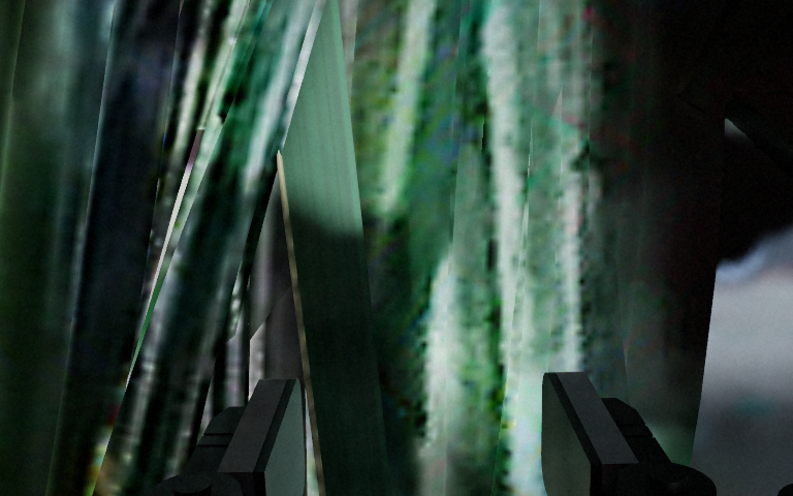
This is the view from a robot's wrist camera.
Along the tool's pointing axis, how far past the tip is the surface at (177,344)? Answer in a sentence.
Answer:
Along where the gripper points, the separation between its tips and the surface at (177,344) is 3.0 in.
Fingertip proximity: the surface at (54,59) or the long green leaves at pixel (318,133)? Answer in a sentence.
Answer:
Out of the surface at (54,59) and the long green leaves at pixel (318,133), the TCP is closer to the long green leaves at pixel (318,133).
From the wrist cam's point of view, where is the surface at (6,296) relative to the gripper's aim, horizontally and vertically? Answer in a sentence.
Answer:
Centering the claw on the surface at (6,296) means moving it 4.2 in to the left and 0.1 in up.
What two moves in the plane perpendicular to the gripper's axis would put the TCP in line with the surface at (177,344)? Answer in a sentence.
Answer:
It's 2.5 in to the left and 0.4 in down in the gripper's frame.
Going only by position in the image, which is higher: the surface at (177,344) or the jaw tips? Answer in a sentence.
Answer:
In the image, the surface at (177,344) appears higher than the jaw tips.
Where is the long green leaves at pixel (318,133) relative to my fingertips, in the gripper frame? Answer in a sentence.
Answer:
It's 1.0 in to the left, 1.7 in up and 3.5 in forward in the gripper's frame.
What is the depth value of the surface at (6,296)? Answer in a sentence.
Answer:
Measured from the camera, the surface at (6,296) is 8.8 in away.
